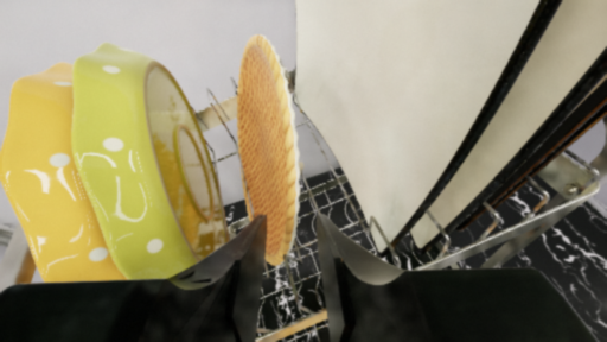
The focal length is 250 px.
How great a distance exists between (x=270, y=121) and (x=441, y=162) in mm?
136

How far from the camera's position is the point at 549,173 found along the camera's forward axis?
0.600 ft

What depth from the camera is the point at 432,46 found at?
11.3cm

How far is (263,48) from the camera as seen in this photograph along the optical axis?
154mm

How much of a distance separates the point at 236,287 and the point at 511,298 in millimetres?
67

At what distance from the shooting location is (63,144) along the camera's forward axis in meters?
0.119

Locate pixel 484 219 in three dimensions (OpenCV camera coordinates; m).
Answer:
(0.363, 0.096, 0.504)

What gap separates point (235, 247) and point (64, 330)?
2.69 inches

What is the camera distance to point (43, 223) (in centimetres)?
11.0

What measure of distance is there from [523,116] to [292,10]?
352 mm

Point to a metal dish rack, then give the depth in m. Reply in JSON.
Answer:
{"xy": [564, 170], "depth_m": 0.171}

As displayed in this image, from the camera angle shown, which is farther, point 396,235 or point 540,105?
point 396,235

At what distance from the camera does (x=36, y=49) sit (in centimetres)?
33.4

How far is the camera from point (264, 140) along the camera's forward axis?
0.236 meters

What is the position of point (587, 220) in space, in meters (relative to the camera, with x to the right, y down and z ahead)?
(0.520, 0.090, 0.460)

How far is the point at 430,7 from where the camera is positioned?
10.9 cm

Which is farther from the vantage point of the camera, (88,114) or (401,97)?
(401,97)

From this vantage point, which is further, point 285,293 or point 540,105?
point 285,293
